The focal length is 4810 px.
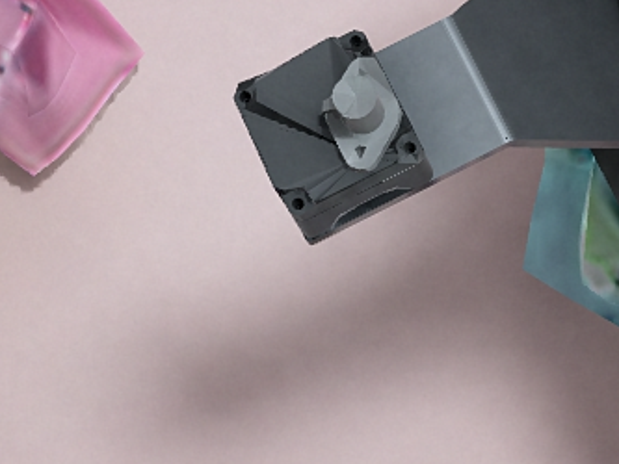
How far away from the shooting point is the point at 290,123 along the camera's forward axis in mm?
810

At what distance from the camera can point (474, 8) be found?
833mm

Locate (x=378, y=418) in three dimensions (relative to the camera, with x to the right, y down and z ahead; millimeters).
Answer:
(14, 38, 980)

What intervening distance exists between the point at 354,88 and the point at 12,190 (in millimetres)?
228

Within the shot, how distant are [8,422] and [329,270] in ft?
0.245

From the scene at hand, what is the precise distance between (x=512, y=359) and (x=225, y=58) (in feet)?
0.318

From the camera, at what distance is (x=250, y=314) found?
39.14 inches

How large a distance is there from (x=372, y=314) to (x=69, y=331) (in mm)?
63

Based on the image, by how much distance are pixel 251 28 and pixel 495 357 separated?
98mm

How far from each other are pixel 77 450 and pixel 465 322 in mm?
84

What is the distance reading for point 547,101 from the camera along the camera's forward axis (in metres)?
0.830

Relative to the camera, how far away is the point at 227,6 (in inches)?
40.80

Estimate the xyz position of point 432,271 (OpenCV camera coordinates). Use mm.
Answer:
(25, 8, 998)

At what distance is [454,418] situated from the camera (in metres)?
0.979

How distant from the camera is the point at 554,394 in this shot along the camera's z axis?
0.981 m

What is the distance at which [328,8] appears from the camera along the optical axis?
3.395 feet

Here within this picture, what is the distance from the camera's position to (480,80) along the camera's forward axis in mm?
828

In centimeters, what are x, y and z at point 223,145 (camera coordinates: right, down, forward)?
(-1.8, -1.8, 101.7)
